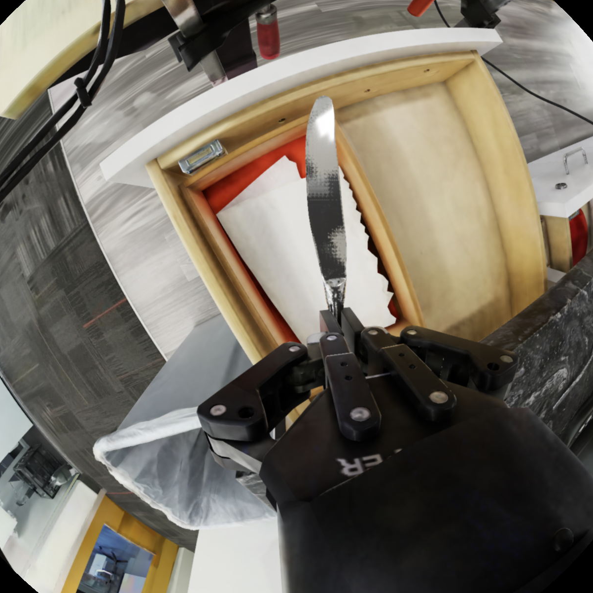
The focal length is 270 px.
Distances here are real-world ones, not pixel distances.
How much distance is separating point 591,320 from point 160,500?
887mm

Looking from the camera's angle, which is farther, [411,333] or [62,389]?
[62,389]

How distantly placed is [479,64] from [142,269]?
1.181m

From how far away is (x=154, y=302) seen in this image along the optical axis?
1.033 meters

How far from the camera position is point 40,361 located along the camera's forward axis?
3.562ft

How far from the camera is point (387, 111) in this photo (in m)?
0.254

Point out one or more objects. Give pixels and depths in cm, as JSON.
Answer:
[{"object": "silver knife", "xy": [321, 187], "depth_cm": 14.4}]

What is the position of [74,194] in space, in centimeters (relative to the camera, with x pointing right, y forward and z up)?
(-99.0, 85.7, 45.1)

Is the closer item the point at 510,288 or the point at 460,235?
the point at 460,235

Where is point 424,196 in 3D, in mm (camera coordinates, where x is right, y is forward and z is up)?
(155, 287, 120)

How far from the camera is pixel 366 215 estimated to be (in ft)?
0.877

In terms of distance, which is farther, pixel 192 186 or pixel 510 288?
pixel 510 288

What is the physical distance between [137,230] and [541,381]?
1231 mm

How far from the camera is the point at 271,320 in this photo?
293mm

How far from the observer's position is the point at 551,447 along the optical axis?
2.7 cm

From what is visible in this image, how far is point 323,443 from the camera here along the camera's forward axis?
2.68 inches

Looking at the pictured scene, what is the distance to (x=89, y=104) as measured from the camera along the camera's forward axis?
0.060m

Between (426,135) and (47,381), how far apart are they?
2.068m
